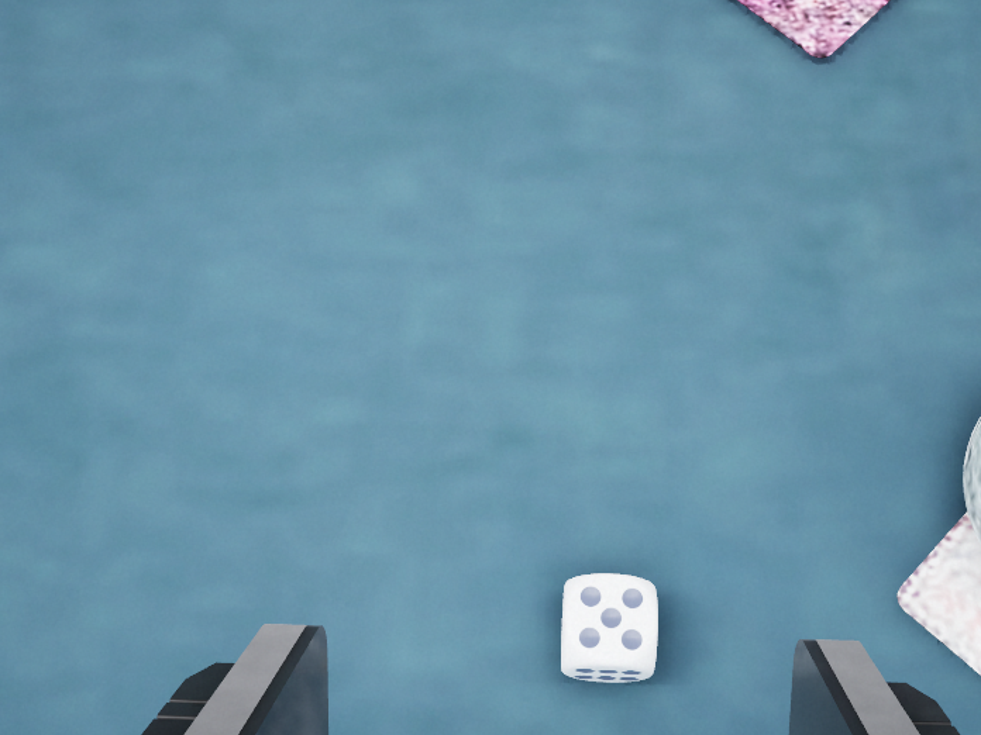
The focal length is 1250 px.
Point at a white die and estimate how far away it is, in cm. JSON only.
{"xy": [611, 614], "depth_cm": 23.0}
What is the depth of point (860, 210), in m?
0.284
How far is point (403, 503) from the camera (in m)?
0.256
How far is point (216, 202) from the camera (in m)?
0.284
